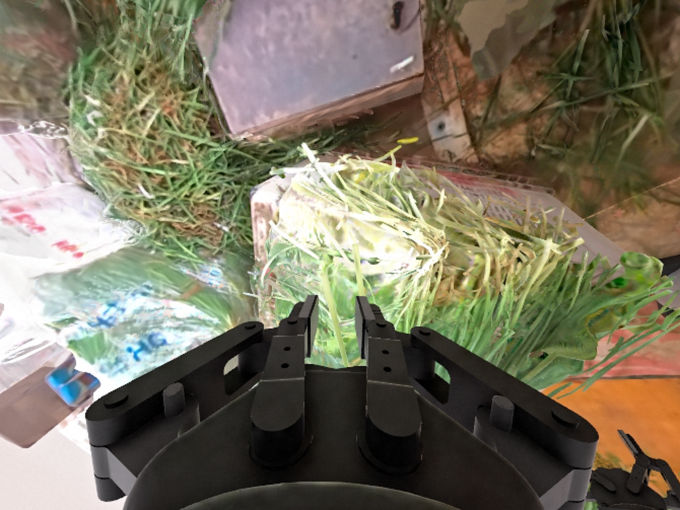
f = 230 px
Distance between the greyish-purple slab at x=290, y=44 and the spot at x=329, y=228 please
0.322m

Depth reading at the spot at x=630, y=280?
0.294m

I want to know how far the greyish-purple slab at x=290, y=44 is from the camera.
0.349m

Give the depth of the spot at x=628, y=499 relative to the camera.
0.397m

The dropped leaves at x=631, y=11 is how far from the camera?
0.397m

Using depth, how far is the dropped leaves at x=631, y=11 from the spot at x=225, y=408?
0.769m

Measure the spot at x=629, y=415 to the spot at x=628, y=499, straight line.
0.488m

